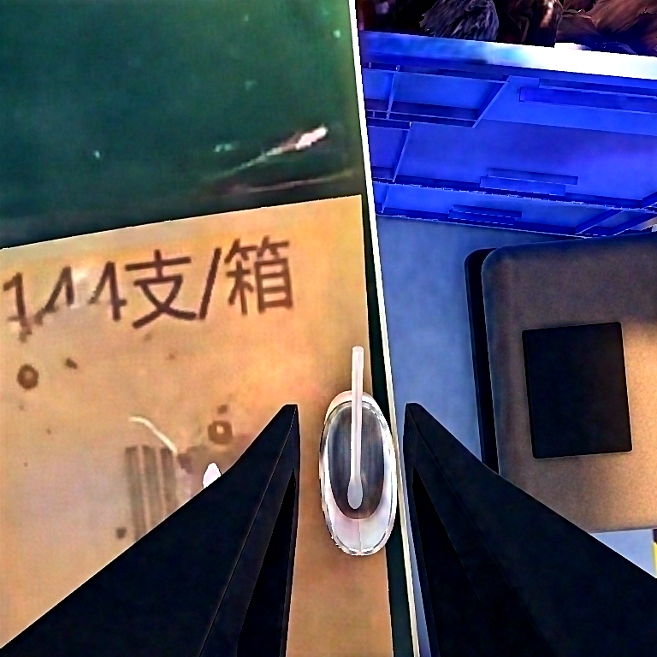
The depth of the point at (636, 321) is 747 millimeters.
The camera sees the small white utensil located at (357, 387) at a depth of 144 millimeters.
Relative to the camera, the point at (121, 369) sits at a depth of 183 millimeters.
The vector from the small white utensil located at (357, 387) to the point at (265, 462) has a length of 67 millimeters.
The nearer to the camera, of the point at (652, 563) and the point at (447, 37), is the point at (447, 37).
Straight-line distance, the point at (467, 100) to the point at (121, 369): 455 millimeters.
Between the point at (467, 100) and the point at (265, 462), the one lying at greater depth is the point at (467, 100).
